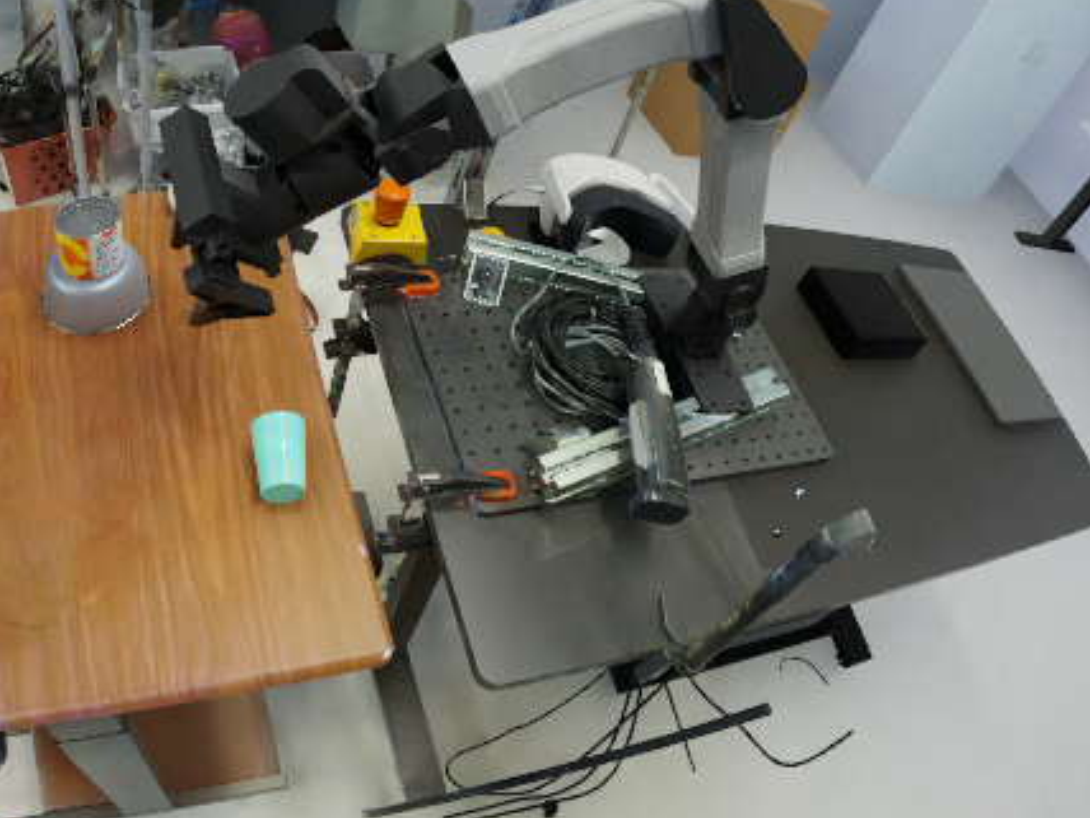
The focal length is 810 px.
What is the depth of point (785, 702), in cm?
157.5
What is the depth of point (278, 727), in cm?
133.8
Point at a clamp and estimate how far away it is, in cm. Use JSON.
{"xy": [403, 528], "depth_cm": 75.0}
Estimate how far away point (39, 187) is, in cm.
179.0
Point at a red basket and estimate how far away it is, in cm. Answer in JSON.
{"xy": [39, 164], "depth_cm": 172.5}
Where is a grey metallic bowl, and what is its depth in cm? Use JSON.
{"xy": [131, 299], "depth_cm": 73.7}
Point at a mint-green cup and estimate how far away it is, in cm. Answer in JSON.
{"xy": [286, 429], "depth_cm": 67.2}
